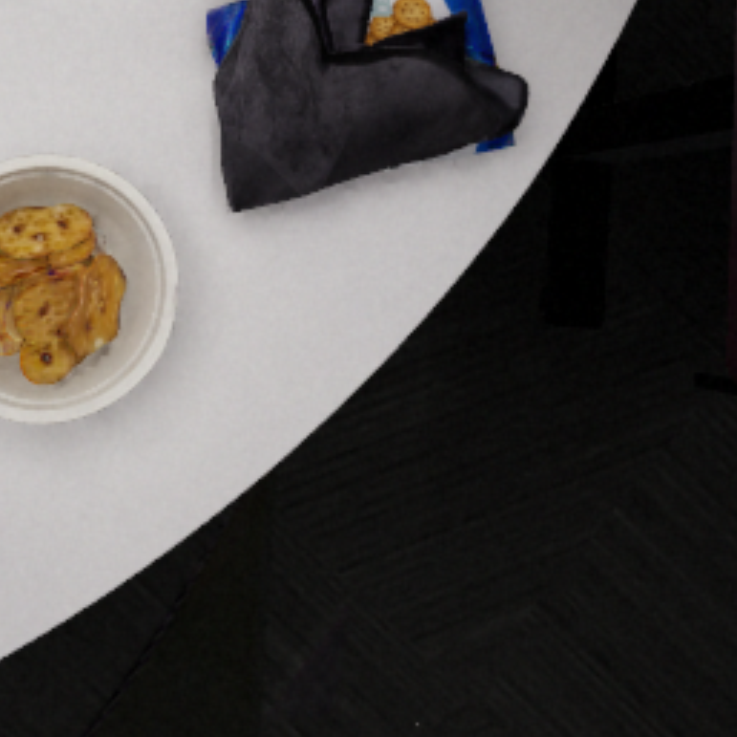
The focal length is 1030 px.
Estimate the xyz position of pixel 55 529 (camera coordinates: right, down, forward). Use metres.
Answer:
(-0.196, 0.098, 0.648)

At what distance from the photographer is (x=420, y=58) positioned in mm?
605

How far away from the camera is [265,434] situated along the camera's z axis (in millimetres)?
678

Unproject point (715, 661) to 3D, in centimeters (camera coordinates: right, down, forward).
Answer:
(48.6, 40.3, 170.2)

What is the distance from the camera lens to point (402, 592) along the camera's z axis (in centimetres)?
155.6

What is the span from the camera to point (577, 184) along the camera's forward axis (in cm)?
145.6

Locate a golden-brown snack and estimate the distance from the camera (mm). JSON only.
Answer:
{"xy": [107, 279], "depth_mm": 607}

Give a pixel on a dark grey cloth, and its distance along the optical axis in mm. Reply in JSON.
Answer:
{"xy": [291, 41], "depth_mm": 597}

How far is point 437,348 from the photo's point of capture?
1.53 m

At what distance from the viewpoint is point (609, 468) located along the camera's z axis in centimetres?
162.5

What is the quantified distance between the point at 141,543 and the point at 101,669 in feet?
2.84

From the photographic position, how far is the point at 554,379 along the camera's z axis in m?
1.59

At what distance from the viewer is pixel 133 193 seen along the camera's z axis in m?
0.58
